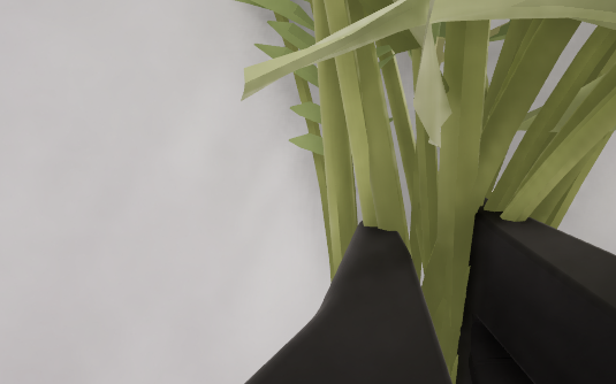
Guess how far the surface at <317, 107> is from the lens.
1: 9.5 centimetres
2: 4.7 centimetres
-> 1
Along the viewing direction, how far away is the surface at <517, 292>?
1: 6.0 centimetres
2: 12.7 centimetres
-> 1
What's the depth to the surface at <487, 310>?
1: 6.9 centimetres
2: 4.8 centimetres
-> 1
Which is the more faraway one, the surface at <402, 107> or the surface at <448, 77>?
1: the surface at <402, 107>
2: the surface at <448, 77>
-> 1
